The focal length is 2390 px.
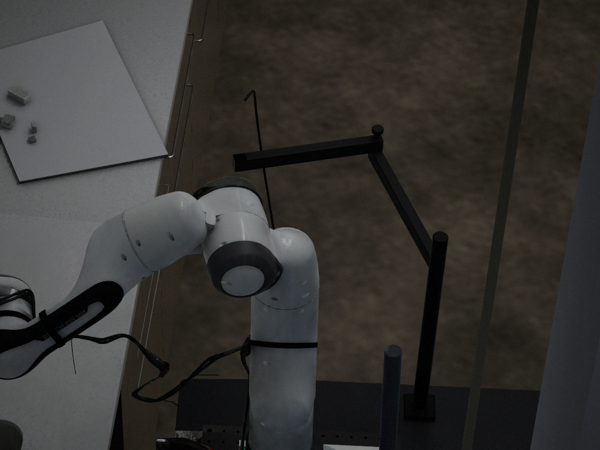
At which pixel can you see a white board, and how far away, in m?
[87, 82], 4.878 m

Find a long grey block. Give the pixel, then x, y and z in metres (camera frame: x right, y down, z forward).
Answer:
(12, 92), at (-0.579, -0.266, 4.817)

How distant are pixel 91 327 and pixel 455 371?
1359 millimetres

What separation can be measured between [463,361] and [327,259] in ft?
1.465

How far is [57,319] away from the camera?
3.726 metres

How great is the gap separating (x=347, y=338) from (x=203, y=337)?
1.106ft

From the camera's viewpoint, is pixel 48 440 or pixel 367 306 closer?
pixel 48 440

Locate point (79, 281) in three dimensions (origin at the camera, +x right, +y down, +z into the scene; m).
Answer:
(-0.344, 0.088, 3.734)

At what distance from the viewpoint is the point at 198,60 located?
558.5 cm

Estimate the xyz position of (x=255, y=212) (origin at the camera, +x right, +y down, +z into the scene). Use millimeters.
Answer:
(-71, -19, 3774)

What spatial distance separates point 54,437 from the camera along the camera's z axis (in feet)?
13.838

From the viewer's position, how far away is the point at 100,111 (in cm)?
481.8

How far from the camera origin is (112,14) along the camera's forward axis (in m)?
5.049

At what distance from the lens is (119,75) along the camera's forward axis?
4.899 meters

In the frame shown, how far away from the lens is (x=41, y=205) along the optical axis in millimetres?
4630

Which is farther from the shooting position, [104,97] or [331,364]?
[331,364]

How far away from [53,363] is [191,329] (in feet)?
4.153

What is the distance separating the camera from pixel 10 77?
4878 millimetres

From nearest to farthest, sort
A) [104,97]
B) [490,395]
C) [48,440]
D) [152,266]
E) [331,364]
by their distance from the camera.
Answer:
[152,266] < [48,440] < [490,395] < [104,97] < [331,364]
